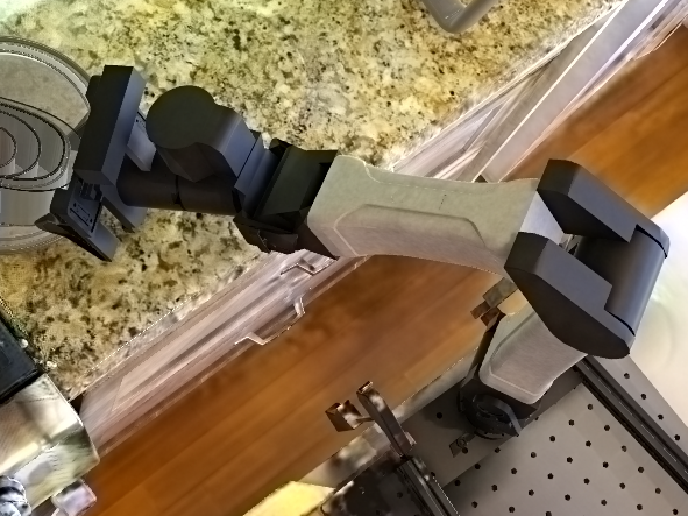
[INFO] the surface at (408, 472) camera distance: 1.42 m.
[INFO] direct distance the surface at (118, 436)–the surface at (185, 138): 1.01 m.
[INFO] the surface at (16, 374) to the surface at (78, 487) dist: 0.13 m.
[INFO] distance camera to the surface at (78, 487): 1.42 m.
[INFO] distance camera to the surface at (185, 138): 1.16 m.
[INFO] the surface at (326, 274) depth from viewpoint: 2.18 m.
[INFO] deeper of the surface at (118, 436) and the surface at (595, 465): The surface at (118, 436).
